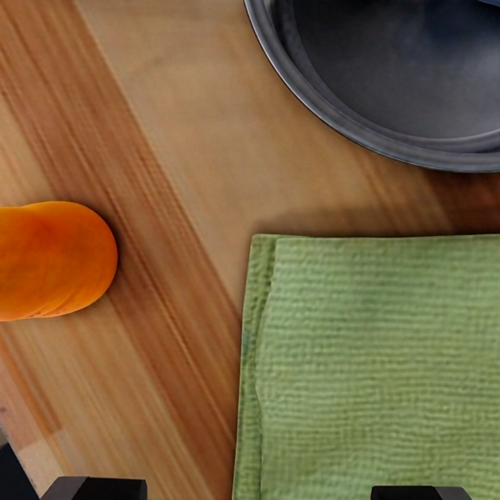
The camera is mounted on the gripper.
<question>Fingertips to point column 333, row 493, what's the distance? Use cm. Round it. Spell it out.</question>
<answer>Four centimetres</answer>
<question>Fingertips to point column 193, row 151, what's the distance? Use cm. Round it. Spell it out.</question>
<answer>Nine centimetres</answer>
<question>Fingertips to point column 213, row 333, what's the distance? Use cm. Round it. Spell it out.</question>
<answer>Five centimetres</answer>
